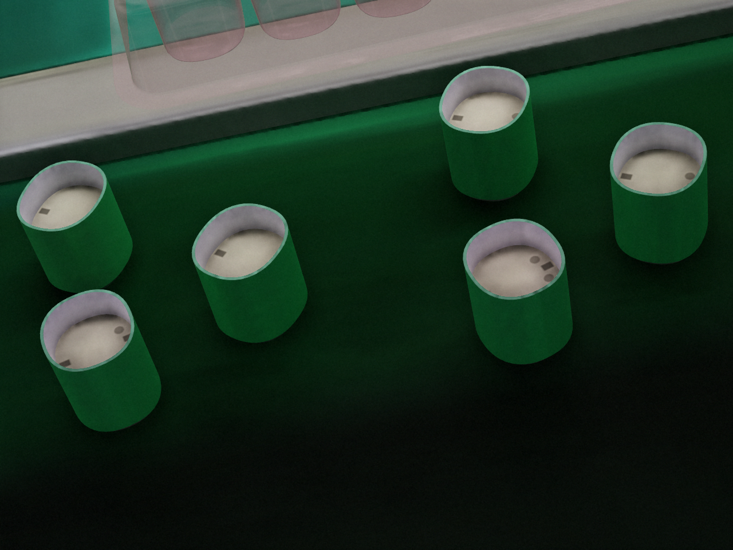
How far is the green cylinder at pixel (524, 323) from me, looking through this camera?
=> 48.1 centimeters
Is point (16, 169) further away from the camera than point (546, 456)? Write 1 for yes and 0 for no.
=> 1
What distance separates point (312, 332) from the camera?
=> 52.4 centimeters
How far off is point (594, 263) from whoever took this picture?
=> 52.2 centimeters
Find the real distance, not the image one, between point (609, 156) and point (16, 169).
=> 20.9 centimeters
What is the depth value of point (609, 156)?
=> 55.1 centimeters
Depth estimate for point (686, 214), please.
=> 49.7 centimeters
